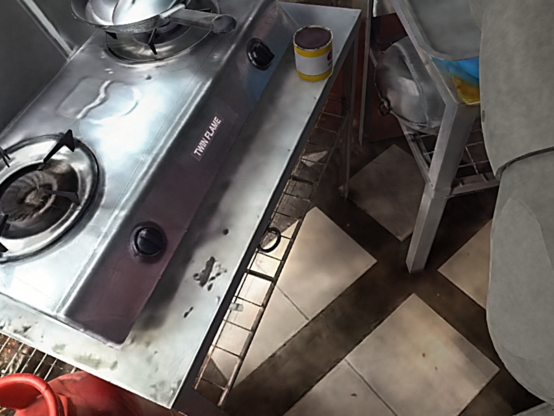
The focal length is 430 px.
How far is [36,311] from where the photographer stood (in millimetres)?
564

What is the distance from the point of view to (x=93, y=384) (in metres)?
0.918

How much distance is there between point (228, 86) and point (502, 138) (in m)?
0.526

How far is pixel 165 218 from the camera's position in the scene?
0.654 metres

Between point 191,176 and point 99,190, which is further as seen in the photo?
point 191,176

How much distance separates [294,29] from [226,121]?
0.955ft

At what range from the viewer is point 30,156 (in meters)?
0.710

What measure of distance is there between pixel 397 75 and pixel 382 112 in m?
0.100

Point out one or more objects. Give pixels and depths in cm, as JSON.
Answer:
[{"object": "steel pan", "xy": [222, 23], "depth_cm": 60.1}, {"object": "steel pot", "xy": [421, 129], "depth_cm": 101.7}]

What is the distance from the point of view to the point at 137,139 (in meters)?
0.698

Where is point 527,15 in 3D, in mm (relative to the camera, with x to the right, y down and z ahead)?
(196, -150, 341)

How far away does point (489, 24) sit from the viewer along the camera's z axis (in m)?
0.376

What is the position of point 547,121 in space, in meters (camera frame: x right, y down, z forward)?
(0.193, -0.062, 0.312)

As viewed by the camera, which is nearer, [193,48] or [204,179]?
[204,179]

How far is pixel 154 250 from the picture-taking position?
621mm

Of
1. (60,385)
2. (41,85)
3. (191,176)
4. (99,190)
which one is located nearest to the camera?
(99,190)

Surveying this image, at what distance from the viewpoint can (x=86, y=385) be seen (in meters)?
0.911

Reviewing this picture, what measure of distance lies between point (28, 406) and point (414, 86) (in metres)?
1.083
